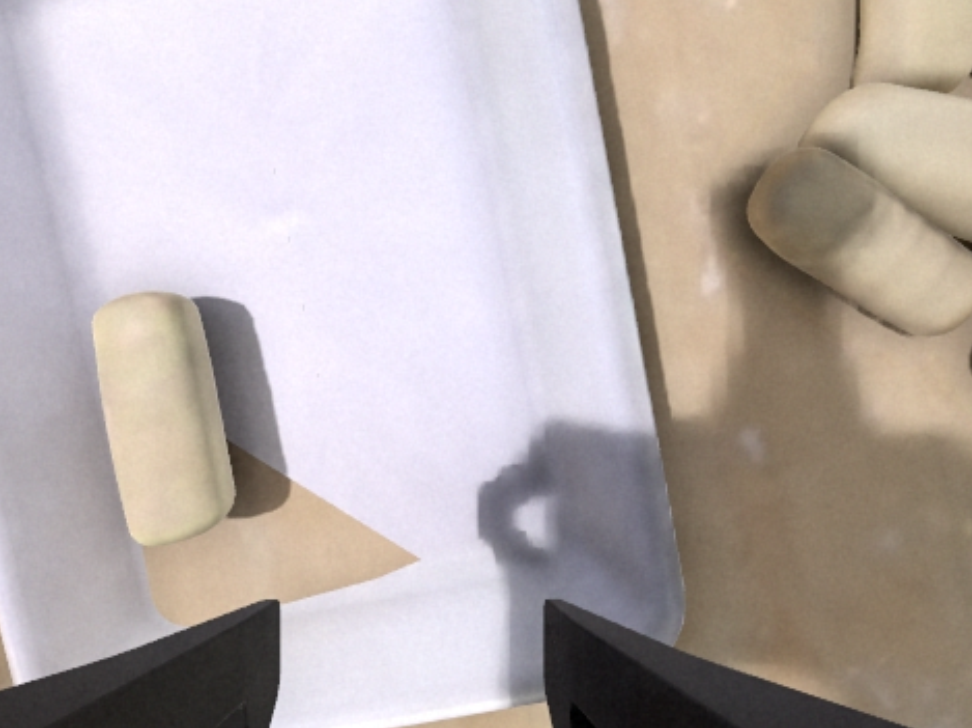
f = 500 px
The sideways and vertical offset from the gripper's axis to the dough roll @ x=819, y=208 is one hundred two millimetres to the right and seventy-eight millimetres up.
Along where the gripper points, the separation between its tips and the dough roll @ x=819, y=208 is forty-eight millimetres.
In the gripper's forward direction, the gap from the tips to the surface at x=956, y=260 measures forty-nine millimetres.
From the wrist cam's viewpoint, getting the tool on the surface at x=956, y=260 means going up.
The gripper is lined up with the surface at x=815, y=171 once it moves one hundred millimetres to the right and eighty-eight millimetres up.
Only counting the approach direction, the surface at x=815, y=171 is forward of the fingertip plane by forty-seven millimetres.
